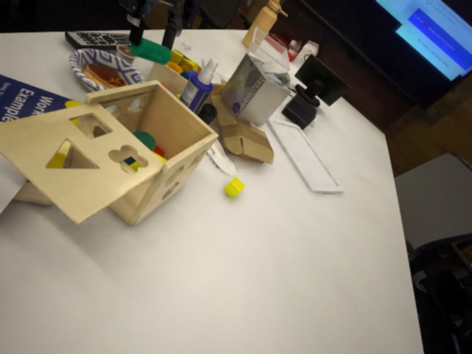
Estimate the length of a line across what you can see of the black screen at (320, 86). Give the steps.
Actual size ≈ 25.3 cm
Edges: (299, 68), (336, 100)
Size in the image = √((336 - 299)² + (100 - 68)²) = 49 px
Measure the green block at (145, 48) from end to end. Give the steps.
Actual size ≈ 6.5 cm
Edges: (131, 44), (170, 57)
Size in the image = √((170 - 131)² + (57 - 44)²) = 41 px
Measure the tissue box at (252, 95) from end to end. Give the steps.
Actual size ≈ 16.4 cm
Edges: (237, 118), (275, 63)
Size in the image = √((275 - 237)² + (118 - 63)²) = 67 px
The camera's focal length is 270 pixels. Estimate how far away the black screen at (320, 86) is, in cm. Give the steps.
Depth = focal length × actual size / size in the image = 270 × 25.3 / 49 = 139.4 cm
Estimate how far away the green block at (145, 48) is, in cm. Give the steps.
Depth = focal length × actual size / size in the image = 270 × 6.5 / 41 = 42.8 cm
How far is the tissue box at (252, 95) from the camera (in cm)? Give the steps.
Depth = focal length × actual size / size in the image = 270 × 16.4 / 67 = 66.1 cm
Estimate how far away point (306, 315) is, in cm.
49.7
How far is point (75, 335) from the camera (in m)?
0.296
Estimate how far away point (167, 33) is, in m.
0.465
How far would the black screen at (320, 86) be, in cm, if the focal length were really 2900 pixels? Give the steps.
Depth = focal length × actual size / size in the image = 2900 × 25.3 / 49 = 1497.3 cm
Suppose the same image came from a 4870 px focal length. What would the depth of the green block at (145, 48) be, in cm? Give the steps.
Depth = focal length × actual size / size in the image = 4870 × 6.5 / 41 = 772.1 cm
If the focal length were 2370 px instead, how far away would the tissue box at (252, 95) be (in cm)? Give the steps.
Depth = focal length × actual size / size in the image = 2370 × 16.4 / 67 = 580.1 cm
